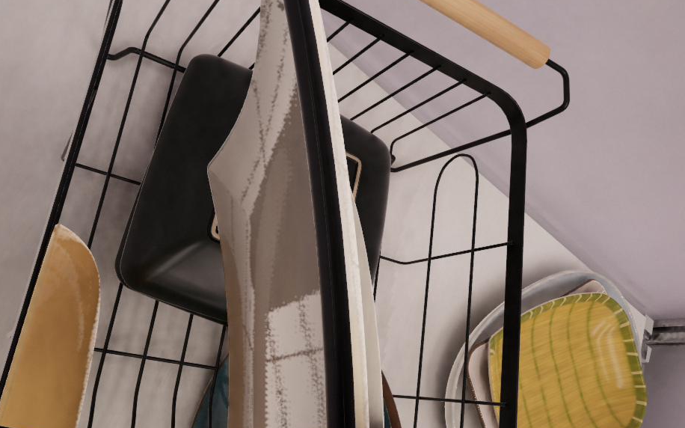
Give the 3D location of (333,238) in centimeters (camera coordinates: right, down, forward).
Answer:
(-0.1, 0.4, 8.6)

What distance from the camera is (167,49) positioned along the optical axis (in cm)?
48.8

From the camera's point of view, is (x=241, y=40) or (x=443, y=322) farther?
(x=443, y=322)

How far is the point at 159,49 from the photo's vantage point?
485 mm

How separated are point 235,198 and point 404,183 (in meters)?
0.341

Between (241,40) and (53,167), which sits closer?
(53,167)

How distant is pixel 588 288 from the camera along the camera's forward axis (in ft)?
2.203

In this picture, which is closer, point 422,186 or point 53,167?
point 53,167

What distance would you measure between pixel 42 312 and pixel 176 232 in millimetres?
179

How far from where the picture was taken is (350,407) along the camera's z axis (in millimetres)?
81

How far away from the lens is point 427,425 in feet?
1.819

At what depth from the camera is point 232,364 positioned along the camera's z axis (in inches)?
11.06

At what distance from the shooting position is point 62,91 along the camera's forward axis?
0.437m

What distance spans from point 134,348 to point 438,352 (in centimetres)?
28.9

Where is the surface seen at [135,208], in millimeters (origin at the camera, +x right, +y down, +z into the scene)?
(-138, -4, 400)

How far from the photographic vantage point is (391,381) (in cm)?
54.2

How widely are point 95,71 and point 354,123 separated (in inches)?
9.93
